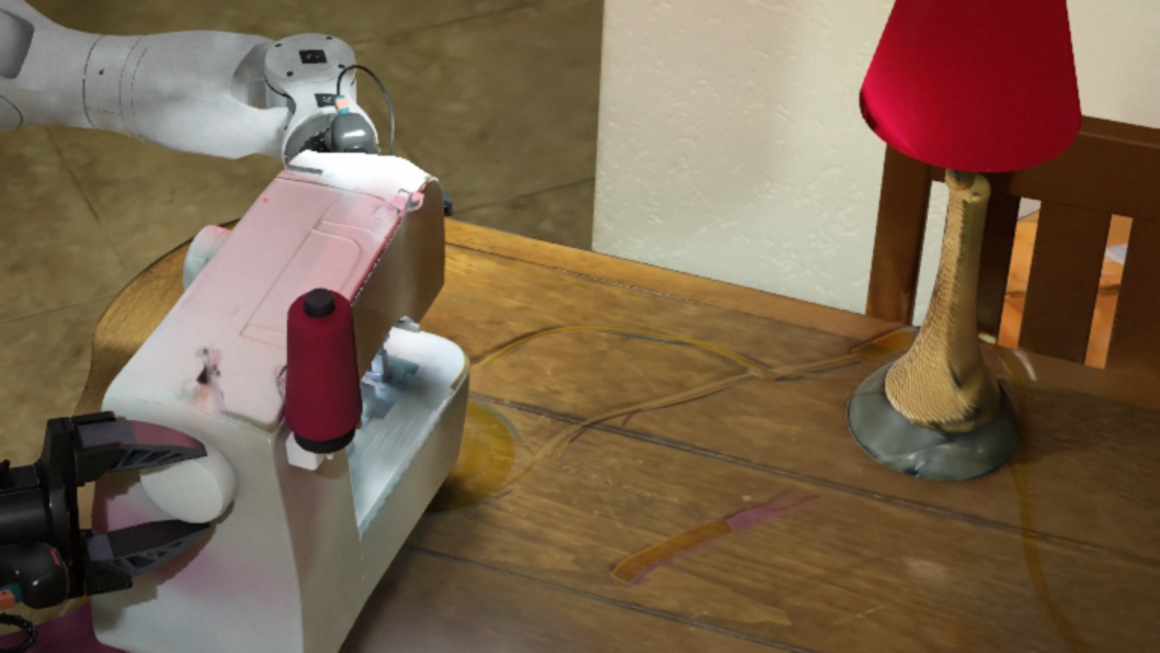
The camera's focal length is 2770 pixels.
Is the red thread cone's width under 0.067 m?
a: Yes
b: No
a
